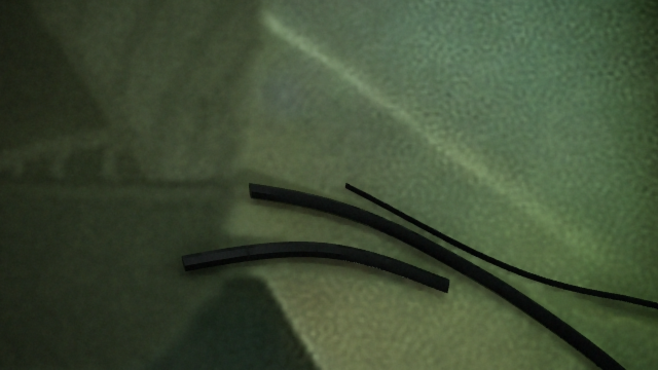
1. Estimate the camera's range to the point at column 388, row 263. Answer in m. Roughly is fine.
0.54 m
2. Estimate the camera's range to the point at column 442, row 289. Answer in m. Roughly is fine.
0.54 m
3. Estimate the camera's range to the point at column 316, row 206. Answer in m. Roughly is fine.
0.55 m
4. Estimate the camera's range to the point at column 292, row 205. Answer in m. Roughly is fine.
0.55 m
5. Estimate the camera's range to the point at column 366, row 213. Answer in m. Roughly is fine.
0.55 m
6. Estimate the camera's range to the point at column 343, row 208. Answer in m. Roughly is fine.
0.55 m
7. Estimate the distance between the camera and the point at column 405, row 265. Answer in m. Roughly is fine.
0.54 m
